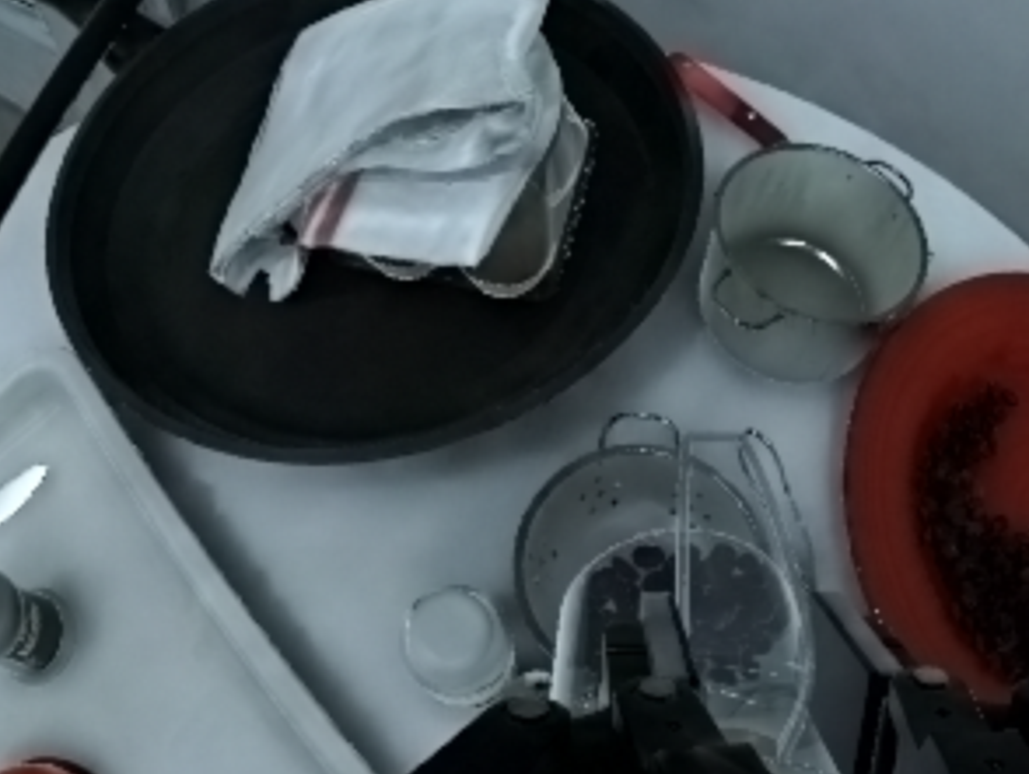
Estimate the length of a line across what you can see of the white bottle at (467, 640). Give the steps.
Physical size ≈ 4.0 cm
Edges: (420, 687), (500, 608)
Size in pixels = √((500 - 420)² + (687 - 608)²) = 112 px
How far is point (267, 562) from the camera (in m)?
0.363
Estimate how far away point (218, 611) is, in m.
0.326
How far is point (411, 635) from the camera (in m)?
0.285
